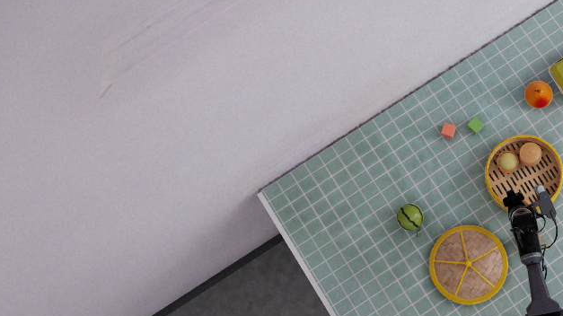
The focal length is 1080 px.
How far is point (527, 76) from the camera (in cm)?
316.0
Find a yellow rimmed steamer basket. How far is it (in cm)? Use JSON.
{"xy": [489, 181], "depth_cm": 306.9}
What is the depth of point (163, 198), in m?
2.733
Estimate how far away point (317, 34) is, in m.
2.371
